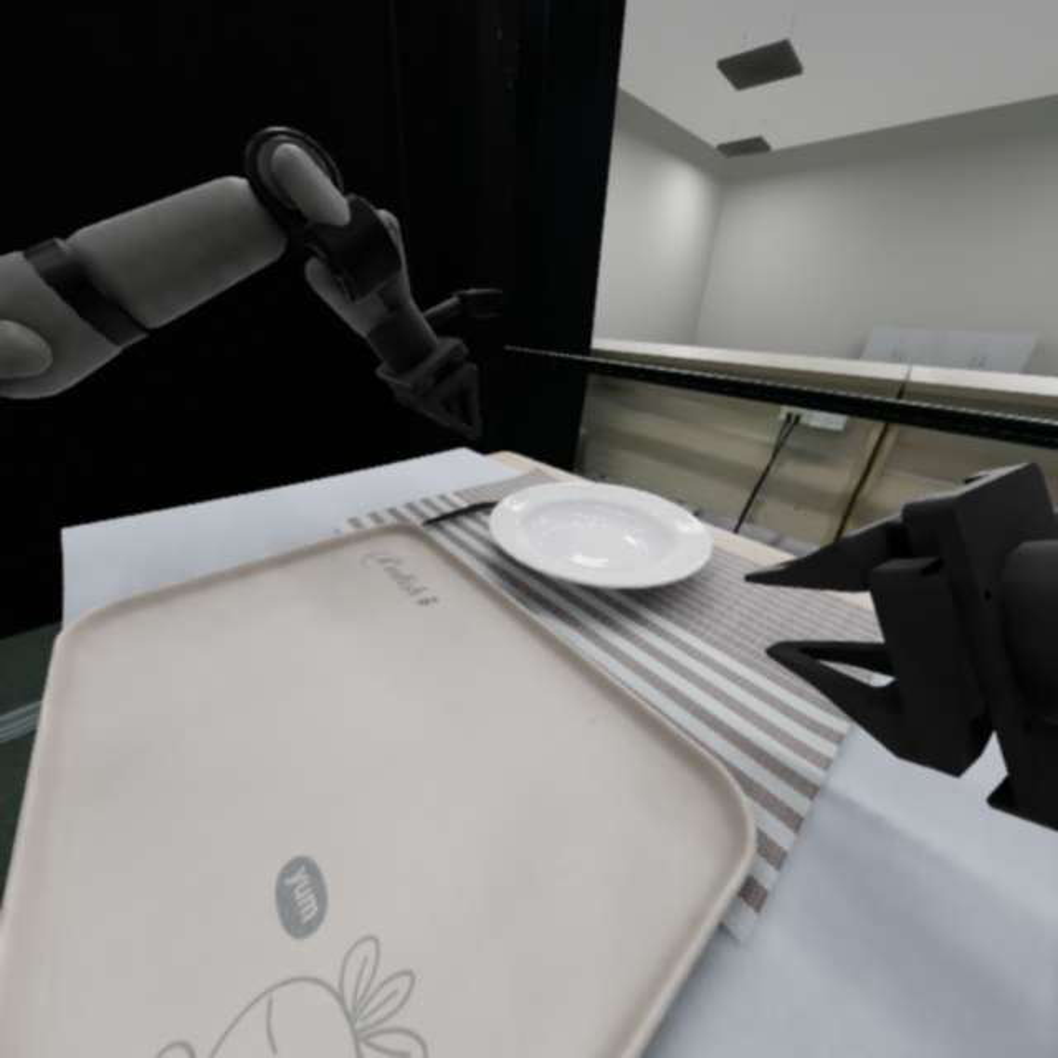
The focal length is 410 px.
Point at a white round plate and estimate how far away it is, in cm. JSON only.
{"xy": [633, 521], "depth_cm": 45.3}
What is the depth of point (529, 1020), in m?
0.14
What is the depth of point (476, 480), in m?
0.59
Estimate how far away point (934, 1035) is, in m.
0.14
